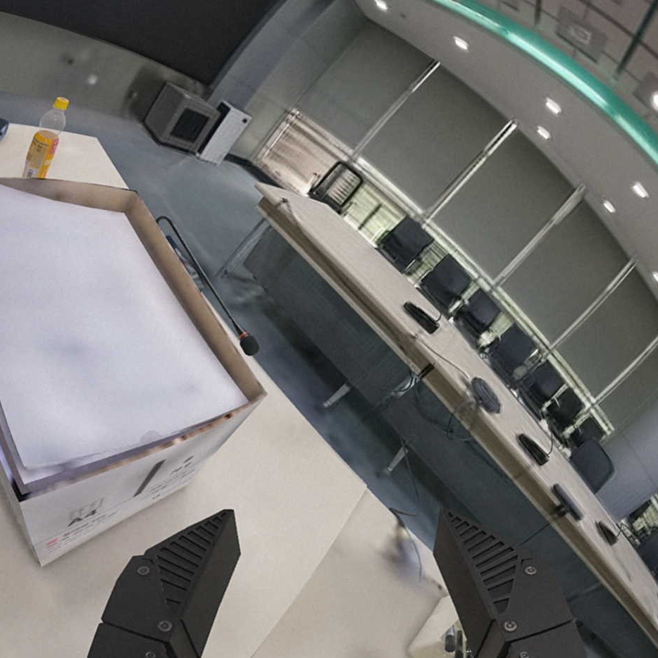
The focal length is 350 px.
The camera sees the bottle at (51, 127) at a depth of 0.454 m.
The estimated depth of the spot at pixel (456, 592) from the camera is 0.101 m.
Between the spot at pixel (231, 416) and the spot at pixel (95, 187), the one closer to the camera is the spot at pixel (231, 416).
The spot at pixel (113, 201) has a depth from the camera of 0.375 m.
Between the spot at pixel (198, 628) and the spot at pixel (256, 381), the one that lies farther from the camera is the spot at pixel (256, 381).
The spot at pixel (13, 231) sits 0.206 m from the camera.
